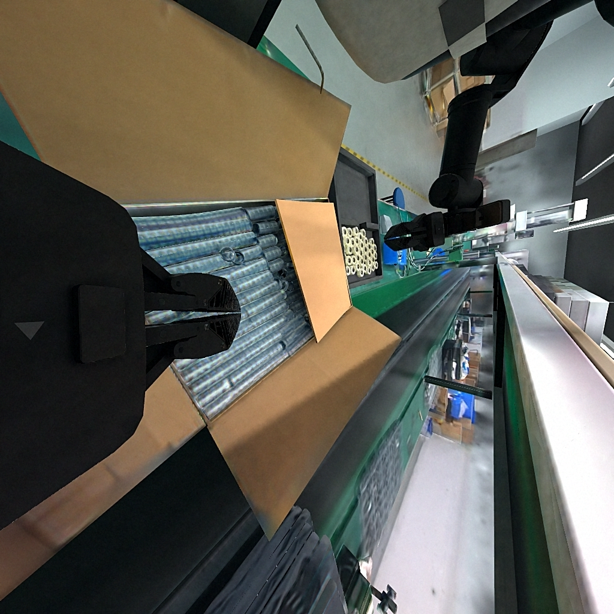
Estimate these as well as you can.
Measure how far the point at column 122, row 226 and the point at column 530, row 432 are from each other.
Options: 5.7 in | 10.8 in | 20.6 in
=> 10.8 in
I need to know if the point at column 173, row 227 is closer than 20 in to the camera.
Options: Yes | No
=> Yes
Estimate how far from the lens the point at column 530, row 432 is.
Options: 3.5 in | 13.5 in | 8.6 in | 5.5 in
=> 5.5 in
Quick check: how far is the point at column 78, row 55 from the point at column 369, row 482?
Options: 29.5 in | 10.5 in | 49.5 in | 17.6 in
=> 49.5 in
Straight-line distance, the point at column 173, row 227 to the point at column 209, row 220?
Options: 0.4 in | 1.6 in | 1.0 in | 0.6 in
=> 1.6 in
